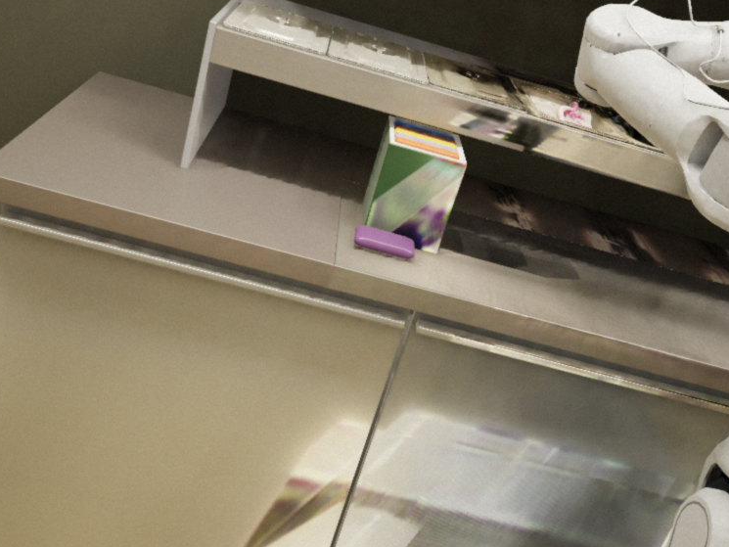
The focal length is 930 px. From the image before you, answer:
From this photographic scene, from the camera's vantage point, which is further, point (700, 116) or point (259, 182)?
point (259, 182)

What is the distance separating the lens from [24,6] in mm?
1886

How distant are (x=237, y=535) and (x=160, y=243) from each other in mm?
572

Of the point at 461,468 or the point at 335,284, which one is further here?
the point at 461,468

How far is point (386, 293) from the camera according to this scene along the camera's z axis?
1.399 m

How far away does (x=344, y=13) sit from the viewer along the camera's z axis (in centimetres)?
188.3

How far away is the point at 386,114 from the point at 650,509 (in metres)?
0.940

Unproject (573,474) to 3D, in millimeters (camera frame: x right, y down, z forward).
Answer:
(354, 339, 1562)

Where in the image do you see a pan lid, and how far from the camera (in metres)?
(404,62), 1.587 metres

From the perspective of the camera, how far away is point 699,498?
1.220 m

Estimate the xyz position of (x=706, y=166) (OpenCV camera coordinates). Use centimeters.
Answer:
(40.1, -12.5, 110.0)

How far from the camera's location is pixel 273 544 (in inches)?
64.25

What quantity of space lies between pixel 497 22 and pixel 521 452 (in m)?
0.870

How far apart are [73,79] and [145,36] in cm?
18.0

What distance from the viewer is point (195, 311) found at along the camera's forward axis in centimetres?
144.7

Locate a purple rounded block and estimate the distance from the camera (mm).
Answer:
(369, 239), 1457 mm

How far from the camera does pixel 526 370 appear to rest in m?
1.482

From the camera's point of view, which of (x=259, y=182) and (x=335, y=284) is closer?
(x=335, y=284)

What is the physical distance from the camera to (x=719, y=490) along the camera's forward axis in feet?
3.989
